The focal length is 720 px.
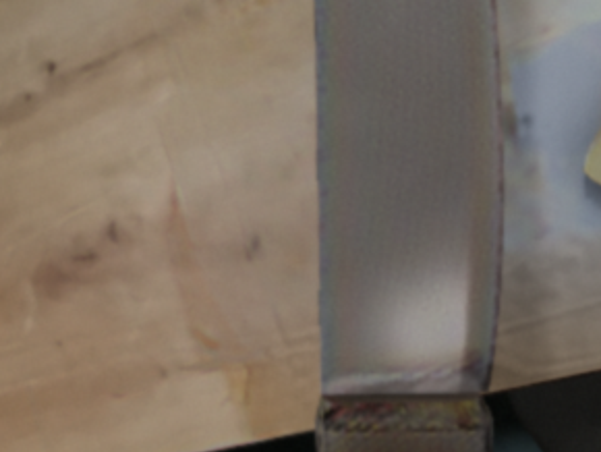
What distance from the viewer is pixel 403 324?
4.44 inches

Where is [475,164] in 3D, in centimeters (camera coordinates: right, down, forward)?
(2.7, -0.9, 10.7)

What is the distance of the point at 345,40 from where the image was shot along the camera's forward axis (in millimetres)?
105

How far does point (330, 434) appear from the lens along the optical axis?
4.42 inches

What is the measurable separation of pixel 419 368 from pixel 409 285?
0.013 meters

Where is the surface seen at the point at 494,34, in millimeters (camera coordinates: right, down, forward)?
(29, -29, 104)

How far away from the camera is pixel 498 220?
0.357 ft

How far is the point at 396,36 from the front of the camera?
105mm

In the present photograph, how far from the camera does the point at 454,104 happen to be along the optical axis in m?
0.106

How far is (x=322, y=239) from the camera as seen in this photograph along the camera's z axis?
0.111 meters

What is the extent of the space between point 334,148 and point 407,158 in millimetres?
11

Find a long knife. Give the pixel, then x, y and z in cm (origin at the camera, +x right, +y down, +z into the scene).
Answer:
(394, 113), at (1.4, -1.7, 10.7)

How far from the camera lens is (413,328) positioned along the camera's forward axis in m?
0.113
